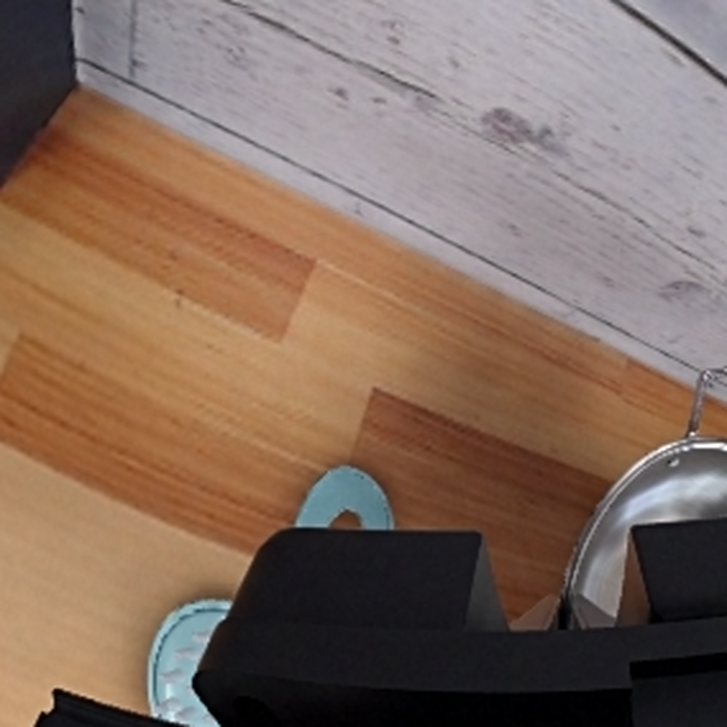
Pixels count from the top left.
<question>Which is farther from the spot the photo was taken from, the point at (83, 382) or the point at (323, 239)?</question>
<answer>the point at (323, 239)</answer>
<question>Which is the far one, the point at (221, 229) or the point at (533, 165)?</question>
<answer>the point at (221, 229)</answer>
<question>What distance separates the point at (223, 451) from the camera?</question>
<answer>around 7.0 in</answer>
